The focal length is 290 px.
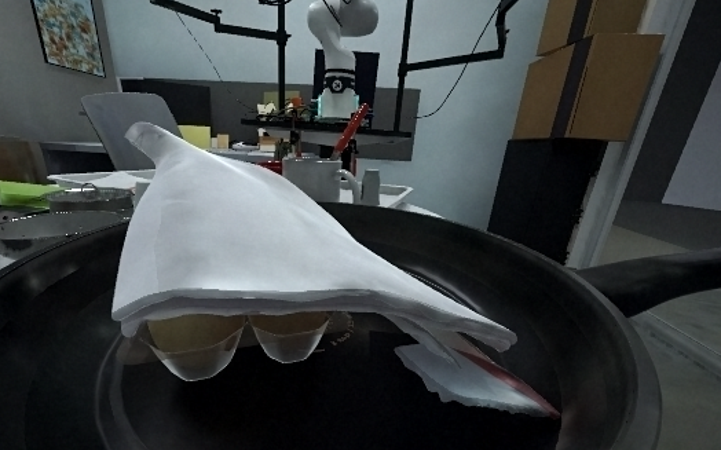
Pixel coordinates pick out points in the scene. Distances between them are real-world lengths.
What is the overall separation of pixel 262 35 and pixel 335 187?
1128mm

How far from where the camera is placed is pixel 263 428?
0.116 m

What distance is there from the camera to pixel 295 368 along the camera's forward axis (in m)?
0.151

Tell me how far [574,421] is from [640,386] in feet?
0.109

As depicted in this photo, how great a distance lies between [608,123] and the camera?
1801 millimetres

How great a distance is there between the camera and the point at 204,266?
6.4 cm

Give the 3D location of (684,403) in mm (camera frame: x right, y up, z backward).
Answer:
(1182, -673, -1147)

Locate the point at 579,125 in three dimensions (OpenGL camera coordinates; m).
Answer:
(1.216, 0.549, -1.801)

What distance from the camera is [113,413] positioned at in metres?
0.113

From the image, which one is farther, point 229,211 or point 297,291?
point 229,211

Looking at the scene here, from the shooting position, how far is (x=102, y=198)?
13.80 inches

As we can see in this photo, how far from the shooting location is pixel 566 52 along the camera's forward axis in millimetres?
1906

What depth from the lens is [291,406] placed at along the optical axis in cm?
12.8

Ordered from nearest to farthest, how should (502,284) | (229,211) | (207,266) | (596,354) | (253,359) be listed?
(207,266), (229,211), (596,354), (253,359), (502,284)

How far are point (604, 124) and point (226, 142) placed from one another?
2.419m

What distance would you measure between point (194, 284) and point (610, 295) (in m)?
0.213

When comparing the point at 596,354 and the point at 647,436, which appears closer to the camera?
the point at 647,436
